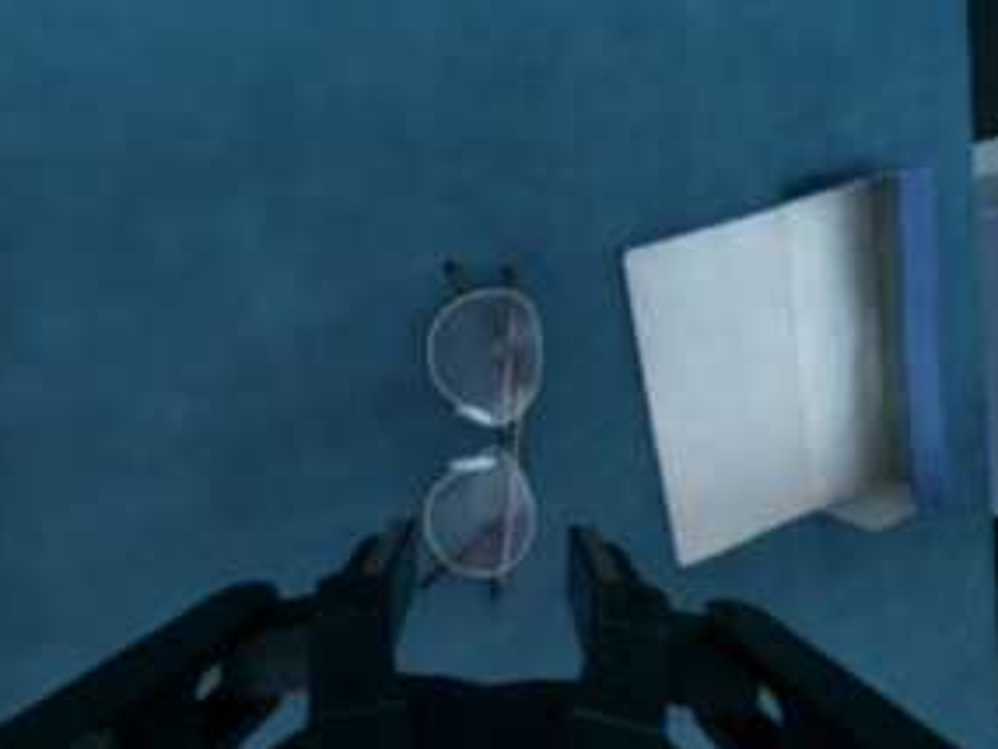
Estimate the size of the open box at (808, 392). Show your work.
Physical span ~ 16.0 cm
Edges: (775, 206), (830, 517)
Apparent span = sqrt((830 - 775)**2 + (517 - 206)**2) = 316 px
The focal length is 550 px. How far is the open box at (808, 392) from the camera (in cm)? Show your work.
Distance = focal length * physical span / apparent span = 550 * 16.0 / 316 = 27.8 cm
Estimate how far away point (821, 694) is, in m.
0.085
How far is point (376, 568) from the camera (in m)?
0.124
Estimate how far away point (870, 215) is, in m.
0.265
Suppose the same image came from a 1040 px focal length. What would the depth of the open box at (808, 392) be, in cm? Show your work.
Distance = focal length * physical span / apparent span = 1040 * 16.0 / 316 = 52.7 cm
